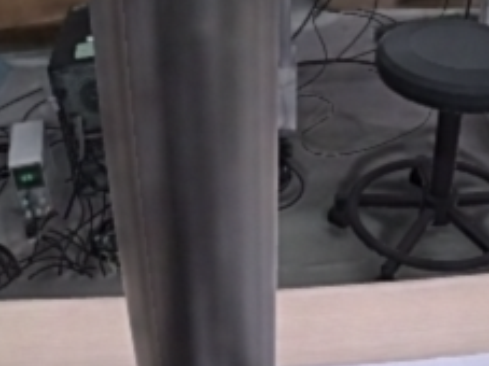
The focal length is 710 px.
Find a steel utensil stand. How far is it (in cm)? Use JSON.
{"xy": [203, 330], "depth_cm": 7.9}
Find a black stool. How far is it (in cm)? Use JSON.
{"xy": [453, 57], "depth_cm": 118.1}
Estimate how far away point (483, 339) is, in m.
0.445
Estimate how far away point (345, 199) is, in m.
1.481
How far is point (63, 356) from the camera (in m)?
0.449
